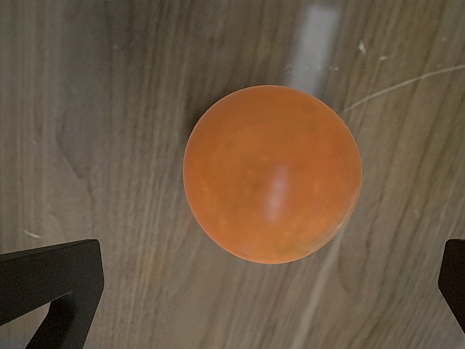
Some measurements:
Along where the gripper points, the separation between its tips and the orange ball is 30 mm.
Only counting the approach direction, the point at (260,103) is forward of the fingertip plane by 45 mm.
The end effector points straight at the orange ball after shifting 6 mm to the right and 16 mm up.
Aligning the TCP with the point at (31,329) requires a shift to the left.
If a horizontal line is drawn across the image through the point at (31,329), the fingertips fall above it.
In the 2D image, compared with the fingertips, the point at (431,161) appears higher.
